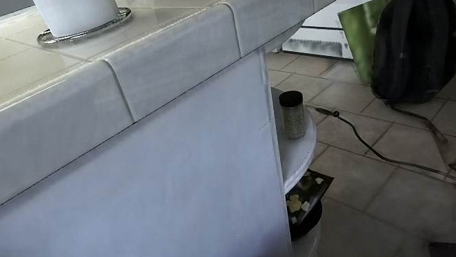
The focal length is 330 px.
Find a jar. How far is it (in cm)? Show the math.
Position in the image: (291, 116)
Opposite edges: (283, 123), (304, 120)
Apparent size = sqrt((304 - 283)^2 + (123 - 120)^2) = 21 px
True size: about 4.2 cm
Distance = focal length * true size / apparent size = 330 * 4.2 / 21 = 66.0 cm
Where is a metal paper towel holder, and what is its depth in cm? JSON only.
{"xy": [125, 16], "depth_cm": 42.1}
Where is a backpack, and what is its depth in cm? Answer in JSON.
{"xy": [432, 21], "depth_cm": 146.6}
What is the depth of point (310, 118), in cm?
71.9
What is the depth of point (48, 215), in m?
0.301
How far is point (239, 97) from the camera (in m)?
0.424
